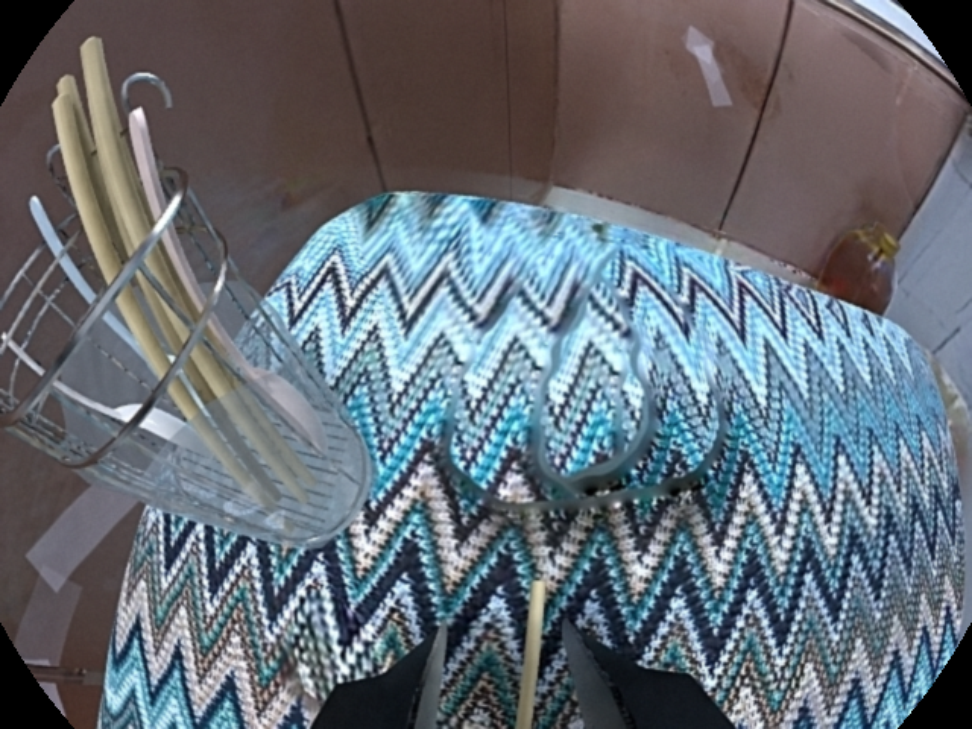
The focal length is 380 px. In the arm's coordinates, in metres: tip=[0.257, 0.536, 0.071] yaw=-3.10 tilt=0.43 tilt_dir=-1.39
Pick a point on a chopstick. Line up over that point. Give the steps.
Chopstick: pixel (530, 644)
Spot straight below the gripper: (507, 603)
Gap right in the picture ≈ 0.009 m
Gap up in the picture ≈ -0.018 m
Picture right, in the arm's axes = (cos(yaw), sin(yaw)) = (cos(-3.10), sin(-3.10)) = (-0.999, -0.042)
Picture up, in the arm's axes = (-sin(yaw), cos(yaw)) = (0.042, -0.999)
Move = gap right × picture right + gap up × picture up = 0.009 × (-0.999, -0.042) + (-0.018) × (0.042, -0.999) = (-0.010, 0.018) m
Target = tip + move = (0.257, 0.536) + (-0.010, 0.018) = (0.247, 0.554) m
Length of the move = √((-0.010)² + 0.018²) = 0.021 m
Lined up before moving (within 0.02 m)? 0.021 ≥ 0.02, so no
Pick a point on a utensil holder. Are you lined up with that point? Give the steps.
Utensil holder: pixel (239, 477)
Spot straight below the gripper: (507, 603)
Gap right in the picture ≈ -0.073 m
Gap up in the picture ≈ 0.032 m
Picture right, in the arm's axes = (cos(yaw), sin(yaw)) = (cos(-3.10), sin(-3.10)) = (-0.999, -0.042)
Picture up, in the arm's axes = (-sin(yaw), cos(yaw)) = (0.042, -0.999)
Move = gap right × picture right + gap up × picture up = -0.073 × (-0.999, -0.042) + 0.032 × (0.042, -0.999) = (0.074, -0.029) m
Target = tip + move = (0.257, 0.536) + (0.074, -0.029) = (0.331, 0.507) m
Length of the move = √(0.074² + (-0.029)²) = 0.079 m
Lined up (within 0.02 m)? 0.079 ≥ 0.02, so no
